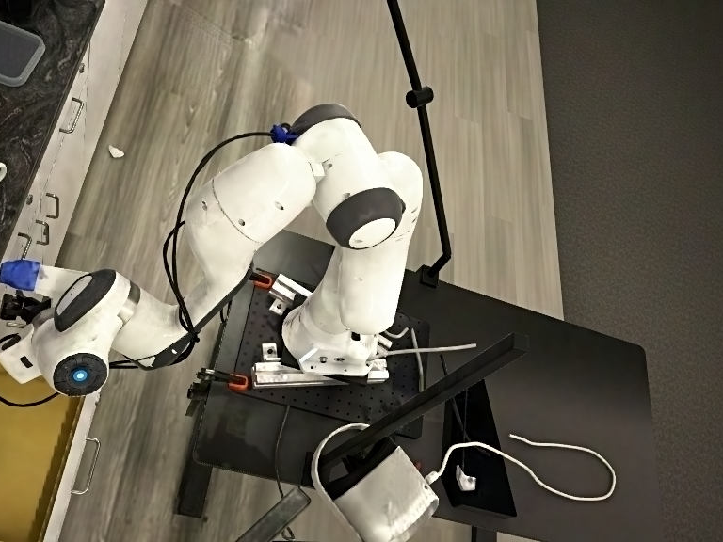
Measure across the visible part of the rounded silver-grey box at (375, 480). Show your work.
True size: about 16.5 cm
Edge pixels: (334, 513), (407, 456)
Size in pixels = sqrt((407 - 334)^2 + (513 - 456)^2) = 93 px
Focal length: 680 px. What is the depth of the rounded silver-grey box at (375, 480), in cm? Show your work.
Distance from the camera = focal length * true size / size in pixels = 680 * 16.5 / 93 = 120.6 cm
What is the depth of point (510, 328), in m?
1.82
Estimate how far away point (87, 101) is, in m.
1.89
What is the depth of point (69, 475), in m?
1.21
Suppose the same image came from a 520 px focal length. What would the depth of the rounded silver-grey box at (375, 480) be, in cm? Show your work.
Distance from the camera = focal length * true size / size in pixels = 520 * 16.5 / 93 = 92.3 cm
